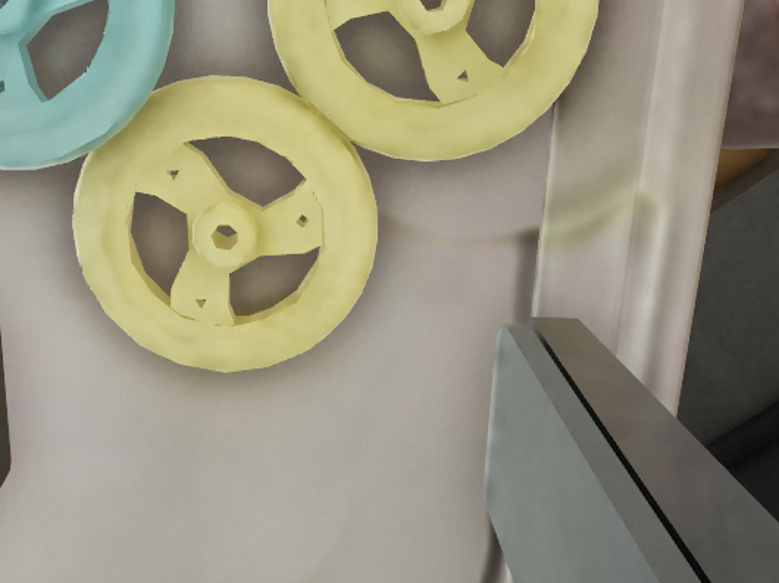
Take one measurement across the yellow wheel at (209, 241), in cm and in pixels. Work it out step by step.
True size ≈ 2.9 cm
Opposite edges: (123, 328), (329, 123)
Size in the image = √((329 − 123)² + (328 − 123)²) = 291 px
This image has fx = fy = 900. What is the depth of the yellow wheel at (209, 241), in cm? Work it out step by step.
Depth = focal length × true size ÷ size in the image = 900 × 2.9 ÷ 291 = 9.0 cm
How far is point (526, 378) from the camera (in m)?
0.064
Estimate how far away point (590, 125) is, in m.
0.090
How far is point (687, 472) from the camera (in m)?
0.052
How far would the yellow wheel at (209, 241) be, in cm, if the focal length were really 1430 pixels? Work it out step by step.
Depth = focal length × true size ÷ size in the image = 1430 × 2.9 ÷ 291 = 14.3 cm
